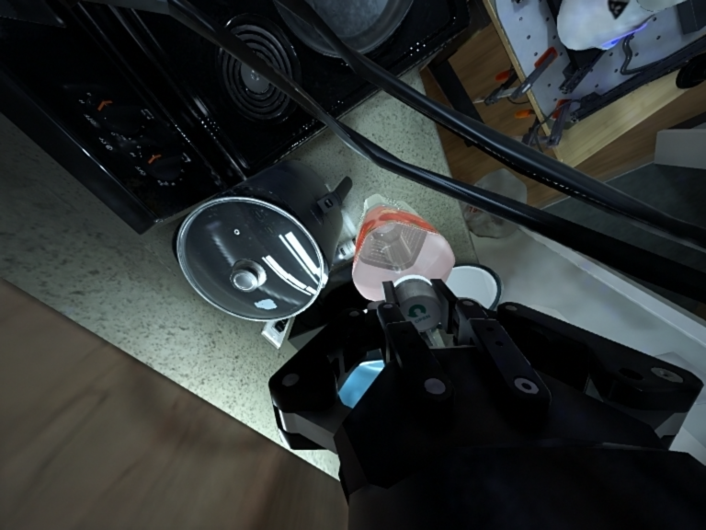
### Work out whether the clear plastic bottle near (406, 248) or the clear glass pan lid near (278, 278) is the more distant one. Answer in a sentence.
It's the clear glass pan lid.

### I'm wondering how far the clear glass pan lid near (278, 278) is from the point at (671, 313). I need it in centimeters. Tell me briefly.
Around 106.0 cm.

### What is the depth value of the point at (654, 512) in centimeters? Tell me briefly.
2.5 cm from the camera.

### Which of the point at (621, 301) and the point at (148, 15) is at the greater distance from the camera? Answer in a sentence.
The farther one is the point at (621, 301).

